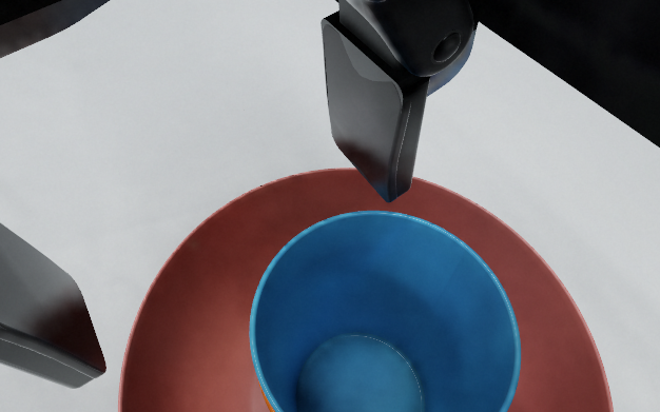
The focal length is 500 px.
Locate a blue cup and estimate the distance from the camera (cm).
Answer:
[411, 369], 22.4 cm

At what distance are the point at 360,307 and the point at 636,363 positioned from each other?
0.476 feet

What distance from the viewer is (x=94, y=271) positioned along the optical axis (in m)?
0.27

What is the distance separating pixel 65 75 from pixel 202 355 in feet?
0.81

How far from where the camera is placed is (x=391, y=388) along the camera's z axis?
219 mm

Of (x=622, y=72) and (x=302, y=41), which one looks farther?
(x=622, y=72)

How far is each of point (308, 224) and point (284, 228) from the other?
13 millimetres

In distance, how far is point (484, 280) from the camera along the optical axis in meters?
0.16

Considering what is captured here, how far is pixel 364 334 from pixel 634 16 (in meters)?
0.46

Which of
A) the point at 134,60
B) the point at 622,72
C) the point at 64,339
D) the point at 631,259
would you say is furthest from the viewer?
the point at 622,72

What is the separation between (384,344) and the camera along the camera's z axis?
230 mm

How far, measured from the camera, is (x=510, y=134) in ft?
1.11

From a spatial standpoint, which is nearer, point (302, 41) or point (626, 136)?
point (626, 136)

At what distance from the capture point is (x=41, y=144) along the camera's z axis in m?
0.32

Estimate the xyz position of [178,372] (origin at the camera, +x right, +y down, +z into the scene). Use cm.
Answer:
(-6.4, 6.8, 21.5)

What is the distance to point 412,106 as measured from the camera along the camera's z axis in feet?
0.27

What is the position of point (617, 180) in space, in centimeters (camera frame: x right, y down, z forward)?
(17.7, -1.7, 32.0)

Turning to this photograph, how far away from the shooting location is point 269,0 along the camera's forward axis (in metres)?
0.41
